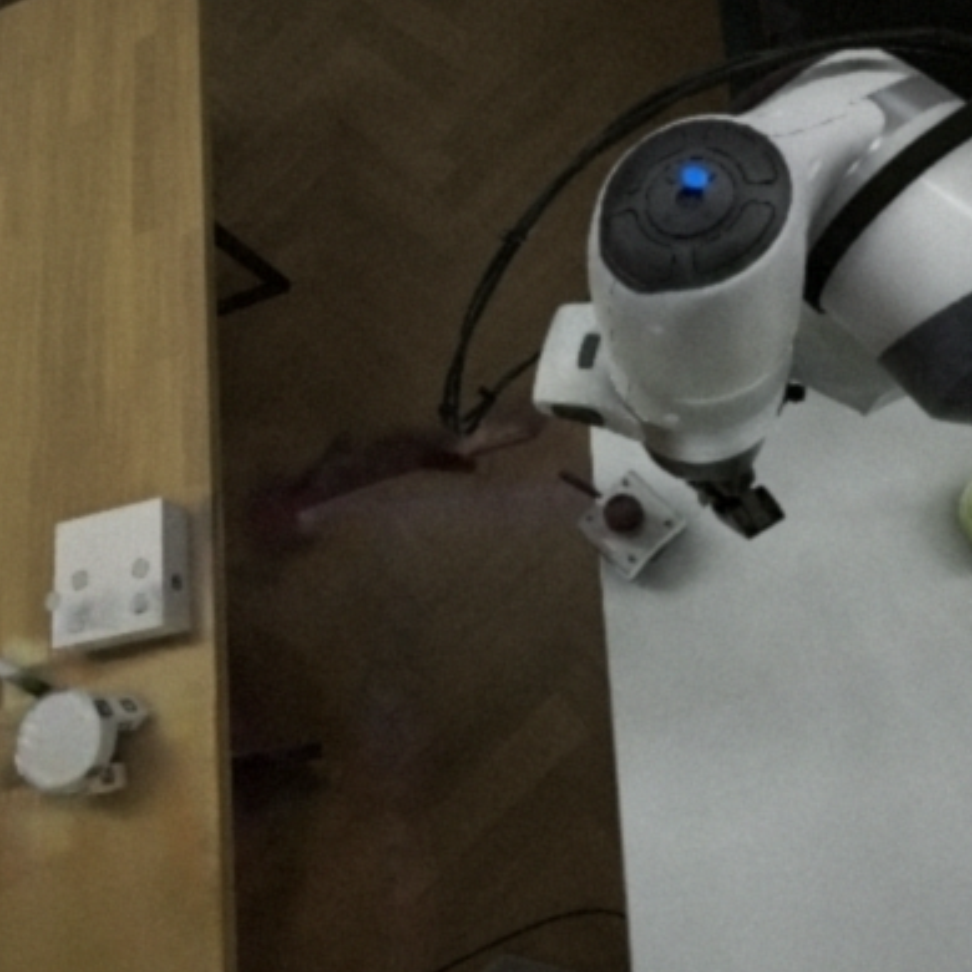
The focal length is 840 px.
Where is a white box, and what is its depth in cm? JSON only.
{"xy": [113, 604], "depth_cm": 103.2}
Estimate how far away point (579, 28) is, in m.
2.012
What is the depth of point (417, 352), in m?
1.866
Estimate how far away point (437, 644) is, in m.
1.642
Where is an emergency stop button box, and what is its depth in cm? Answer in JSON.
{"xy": [626, 514], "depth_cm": 77.8}
